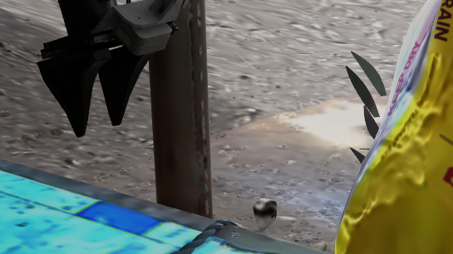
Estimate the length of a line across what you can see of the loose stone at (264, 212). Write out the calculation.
True size ≈ 5.3 cm
Endpoints: (264, 198), (264, 228)
Size in pixels = 228 - 198 = 30 px
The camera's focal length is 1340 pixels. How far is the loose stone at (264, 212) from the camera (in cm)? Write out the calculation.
Distance from the camera = focal length × true size / size in pixels = 1340 × 5.3 / 30 = 236.7 cm
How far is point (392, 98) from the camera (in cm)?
167.1
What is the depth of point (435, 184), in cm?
158.6
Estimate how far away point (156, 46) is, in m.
1.302
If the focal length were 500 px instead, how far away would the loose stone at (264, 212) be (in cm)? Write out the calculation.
Distance from the camera = focal length × true size / size in pixels = 500 × 5.3 / 30 = 88.3 cm
